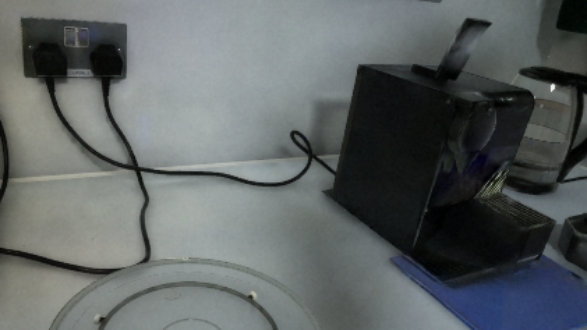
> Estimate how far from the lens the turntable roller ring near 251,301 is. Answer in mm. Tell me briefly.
The camera is 545 millimeters from the turntable roller ring near 251,301.
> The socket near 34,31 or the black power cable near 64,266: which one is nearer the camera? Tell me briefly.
The nearer one is the black power cable.
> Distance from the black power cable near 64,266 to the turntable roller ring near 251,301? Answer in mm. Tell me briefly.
roughly 225 millimeters
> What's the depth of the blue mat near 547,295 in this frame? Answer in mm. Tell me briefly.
Roughly 671 millimeters.
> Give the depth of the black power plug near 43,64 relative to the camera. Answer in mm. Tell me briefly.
694 millimeters or so.
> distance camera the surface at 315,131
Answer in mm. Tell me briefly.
That's 1020 millimeters.
